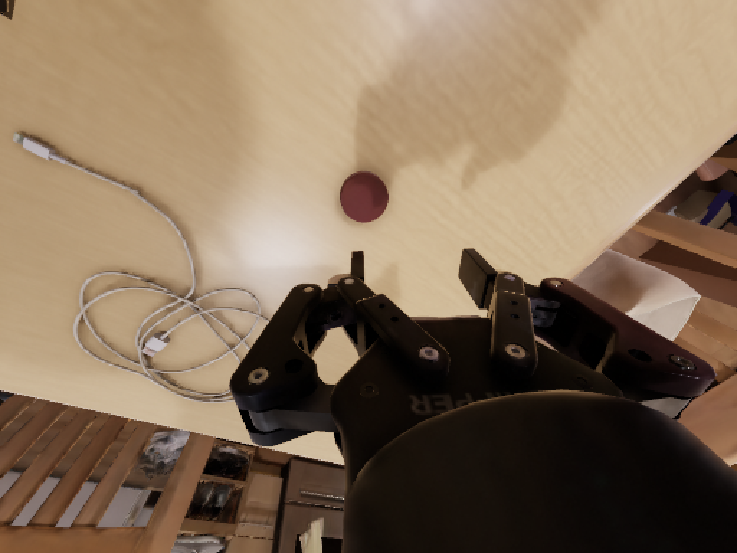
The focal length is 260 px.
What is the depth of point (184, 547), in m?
1.165
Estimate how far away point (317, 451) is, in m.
0.399
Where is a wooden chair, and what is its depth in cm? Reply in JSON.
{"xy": [36, 540], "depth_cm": 33.1}
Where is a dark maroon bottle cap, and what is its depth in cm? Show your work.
Position in the image: (366, 202)
Edges: (364, 171), (364, 223)
Span in the image = 223 - 171 = 52 px
Actual span ≈ 4.1 cm
Depth = focal length × actual span / span in the image = 260 × 4.1 / 52 = 20.5 cm
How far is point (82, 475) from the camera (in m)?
0.395
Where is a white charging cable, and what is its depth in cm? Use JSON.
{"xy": [41, 149], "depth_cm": 17.4}
